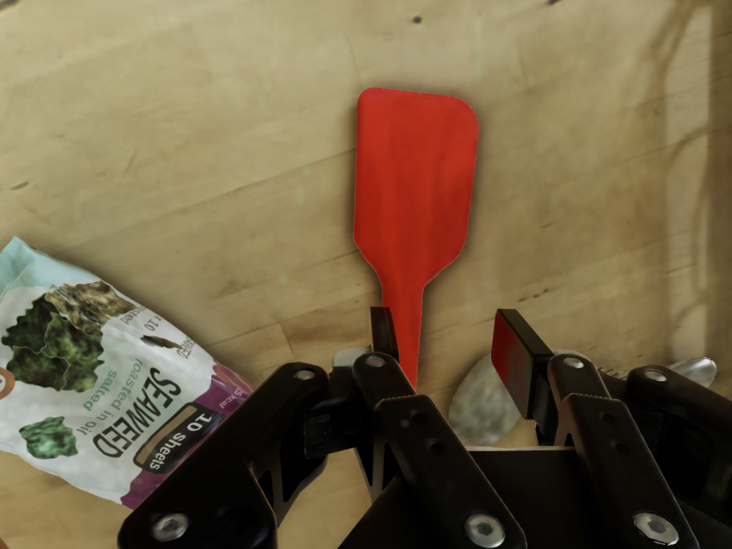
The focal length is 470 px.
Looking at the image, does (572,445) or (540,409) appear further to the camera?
(540,409)

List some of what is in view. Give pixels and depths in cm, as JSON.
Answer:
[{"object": "red spatula", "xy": [422, 139], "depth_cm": 21.2}]

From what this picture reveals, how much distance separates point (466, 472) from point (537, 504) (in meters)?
0.014

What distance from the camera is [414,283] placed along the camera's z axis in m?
0.232

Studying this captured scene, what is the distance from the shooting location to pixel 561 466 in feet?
0.300

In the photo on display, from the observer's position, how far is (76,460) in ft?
0.713

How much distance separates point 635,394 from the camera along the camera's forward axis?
118mm

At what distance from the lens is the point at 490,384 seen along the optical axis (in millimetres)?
253

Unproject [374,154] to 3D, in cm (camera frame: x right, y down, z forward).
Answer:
(0.4, -5.4, 21.3)

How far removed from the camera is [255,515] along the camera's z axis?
76mm

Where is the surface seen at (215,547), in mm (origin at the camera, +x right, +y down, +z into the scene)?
(-22, 41, 70)

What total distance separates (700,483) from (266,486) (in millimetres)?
103

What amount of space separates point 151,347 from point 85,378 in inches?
1.16

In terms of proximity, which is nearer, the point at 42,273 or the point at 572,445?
the point at 572,445

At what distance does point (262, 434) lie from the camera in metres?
0.094

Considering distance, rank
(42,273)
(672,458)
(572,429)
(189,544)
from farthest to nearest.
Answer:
(42,273) > (672,458) > (572,429) > (189,544)

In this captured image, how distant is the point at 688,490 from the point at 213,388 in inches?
6.89

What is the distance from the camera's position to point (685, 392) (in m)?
0.111
